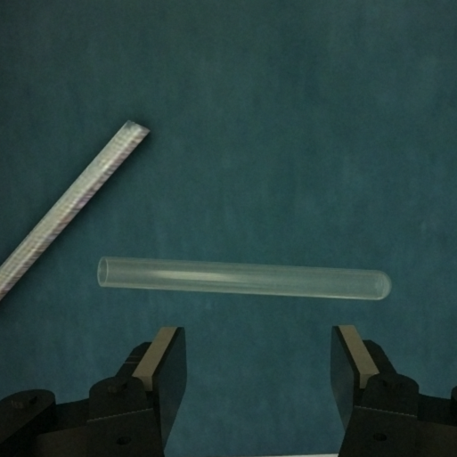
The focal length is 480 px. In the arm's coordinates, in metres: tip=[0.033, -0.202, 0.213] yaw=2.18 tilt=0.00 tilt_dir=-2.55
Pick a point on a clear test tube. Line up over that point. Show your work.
Clear test tube: pixel (329, 284)
Where the gripper would land: (261, 244)
Gap right in the picture ≈ 0.045 m
Gap up in the picture ≈ -0.024 m
Picture right, in the arm's axes = (cos(yaw), sin(yaw)) = (cos(2.18), sin(2.18)) = (-0.572, 0.820)
Picture up, in the arm's axes = (-sin(yaw), cos(yaw)) = (-0.820, -0.572)
Move = gap right × picture right + gap up × picture up = 0.045 × (-0.572, 0.820) + (-0.024) × (-0.820, -0.572) = (-0.006, 0.051) m
New position = tip + move = (0.033, -0.202) + (-0.006, 0.051) = (0.027, -0.151) m
Distance to move = √((-0.006)² + 0.051²) = 0.051 m
Lined up before the move (within 0.02 m)? 0.051 ≥ 0.02, so no
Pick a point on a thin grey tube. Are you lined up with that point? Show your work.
Thin grey tube: pixel (88, 183)
Where the gripper would land: (261, 244)
Gap right in the picture ≈ -0.113 m
Gap up in the picture ≈ 0.045 m
Picture right, in the arm's axes = (cos(yaw), sin(yaw)) = (cos(2.18), sin(2.18)) = (-0.572, 0.820)
Picture up, in the arm's axes = (-sin(yaw), cos(yaw)) = (-0.820, -0.572)
Move = gap right × picture right + gap up × picture up = -0.113 × (-0.572, 0.820) + 0.045 × (-0.820, -0.572) = (0.028, -0.118) m
New position = tip + move = (0.033, -0.202) + (0.028, -0.118) = (0.061, -0.320) m
Distance to move = √(0.028² + (-0.118)²) = 0.121 m
Lined up (within 0.02 m)? 0.121 ≥ 0.02, so no
